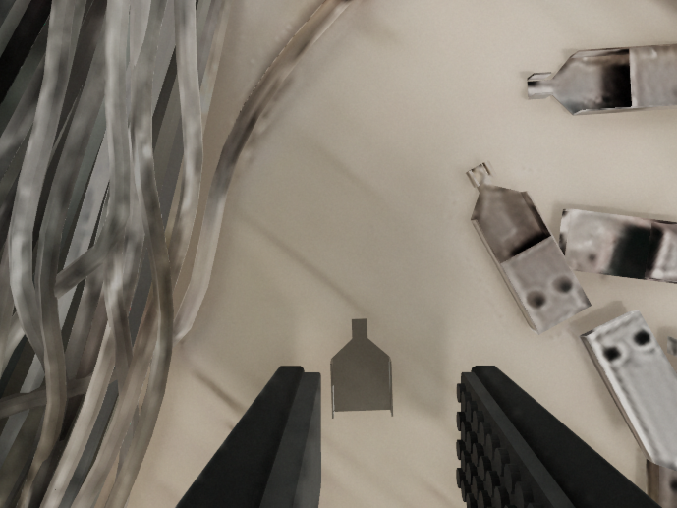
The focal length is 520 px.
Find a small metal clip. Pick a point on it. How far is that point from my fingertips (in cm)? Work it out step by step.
Where the fingertips would meet: at (388, 432), depth ≈ 8.9 cm
Small metal clip: at (362, 383), depth ≈ 10.8 cm
Forward = object depth - fingertip depth = 10.8 - 8.9 = 1.9 cm
Right of the fingertips ≈ -0.4 cm
Down from the fingertips ≈ -0.3 cm
Distance = √(forward² + right² + down²) = √(1.9² + (-0.4)² + (-0.3)²) = 2.0 cm
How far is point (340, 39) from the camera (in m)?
0.108
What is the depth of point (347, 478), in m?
0.109
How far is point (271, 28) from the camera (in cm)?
10.8
